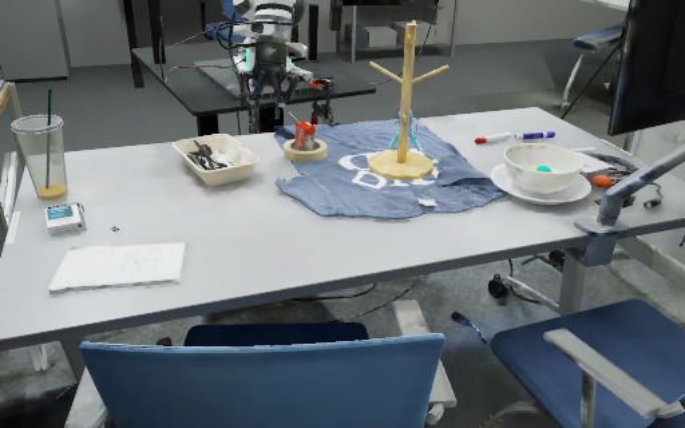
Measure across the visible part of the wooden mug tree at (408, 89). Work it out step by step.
Physical size ≈ 35.7 cm
Edge pixels: (407, 180), (409, 24)
Size in pixels = √((409 − 407)² + (180 − 24)²) = 156 px
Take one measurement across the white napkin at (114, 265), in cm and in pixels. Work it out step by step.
Physical size ≈ 21.9 cm
Edge pixels: (56, 271), (184, 259)
Size in pixels = √((184 − 56)² + (271 − 259)²) = 129 px
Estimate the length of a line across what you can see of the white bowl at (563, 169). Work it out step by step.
Physical size ≈ 16.4 cm
Edge pixels: (505, 168), (581, 168)
Size in pixels = 581 − 505 = 76 px
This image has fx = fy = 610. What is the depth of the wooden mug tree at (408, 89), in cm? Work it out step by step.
Depth = focal length × physical size / size in pixels = 610 × 35.7 / 156 = 139.6 cm
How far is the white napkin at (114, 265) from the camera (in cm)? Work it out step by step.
Depth = focal length × physical size / size in pixels = 610 × 21.9 / 129 = 103.6 cm
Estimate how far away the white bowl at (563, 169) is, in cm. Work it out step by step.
Depth = focal length × physical size / size in pixels = 610 × 16.4 / 76 = 131.6 cm
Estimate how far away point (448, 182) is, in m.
1.433
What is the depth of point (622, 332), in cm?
142.9
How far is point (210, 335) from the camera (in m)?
1.386
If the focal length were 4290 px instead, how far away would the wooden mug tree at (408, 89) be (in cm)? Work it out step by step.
Depth = focal length × physical size / size in pixels = 4290 × 35.7 / 156 = 981.8 cm
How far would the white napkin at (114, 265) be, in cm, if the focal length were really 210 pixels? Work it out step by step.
Depth = focal length × physical size / size in pixels = 210 × 21.9 / 129 = 35.7 cm
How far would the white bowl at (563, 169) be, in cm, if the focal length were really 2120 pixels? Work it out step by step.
Depth = focal length × physical size / size in pixels = 2120 × 16.4 / 76 = 457.5 cm
